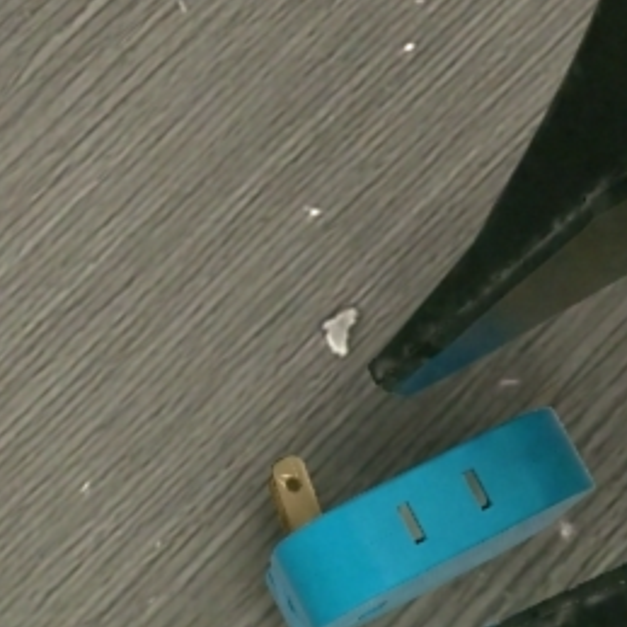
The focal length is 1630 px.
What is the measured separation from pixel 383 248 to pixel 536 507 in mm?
96

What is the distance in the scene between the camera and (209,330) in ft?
1.14

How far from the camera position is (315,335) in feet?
1.14

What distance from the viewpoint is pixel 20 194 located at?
353 mm

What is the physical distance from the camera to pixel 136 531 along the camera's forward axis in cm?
33.3

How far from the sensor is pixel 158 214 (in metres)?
0.35

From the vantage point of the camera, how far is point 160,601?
33.0cm

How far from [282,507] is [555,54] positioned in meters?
0.13

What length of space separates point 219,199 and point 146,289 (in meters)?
0.03

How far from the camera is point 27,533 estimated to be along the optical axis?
0.33 meters

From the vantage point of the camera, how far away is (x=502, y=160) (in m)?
0.36

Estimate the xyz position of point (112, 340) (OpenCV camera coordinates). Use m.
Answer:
(-0.043, 0.006, 0.345)

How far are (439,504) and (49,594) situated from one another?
9.7cm

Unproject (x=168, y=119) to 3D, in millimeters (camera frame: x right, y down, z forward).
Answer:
(-32, -42, 360)
